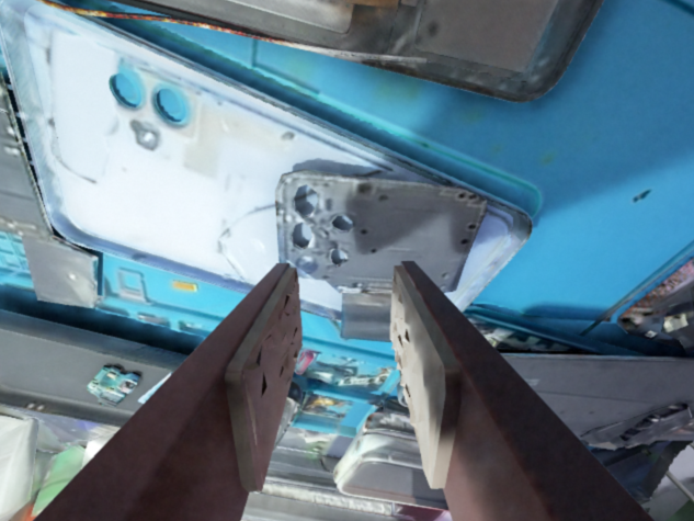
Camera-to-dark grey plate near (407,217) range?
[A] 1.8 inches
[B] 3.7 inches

[B]

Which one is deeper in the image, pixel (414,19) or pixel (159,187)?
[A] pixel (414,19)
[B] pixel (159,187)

[B]

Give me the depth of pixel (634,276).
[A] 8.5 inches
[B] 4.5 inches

[B]

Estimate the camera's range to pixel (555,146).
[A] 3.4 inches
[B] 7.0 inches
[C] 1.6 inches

[A]

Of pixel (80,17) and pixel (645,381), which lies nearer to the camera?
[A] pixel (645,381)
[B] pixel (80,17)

[B]

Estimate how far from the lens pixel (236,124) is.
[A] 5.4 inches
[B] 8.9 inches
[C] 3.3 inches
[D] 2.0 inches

[C]

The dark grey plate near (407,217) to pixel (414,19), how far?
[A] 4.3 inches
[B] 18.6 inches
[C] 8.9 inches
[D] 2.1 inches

[D]

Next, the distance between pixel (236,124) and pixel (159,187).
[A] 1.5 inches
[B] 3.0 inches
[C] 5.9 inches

[A]

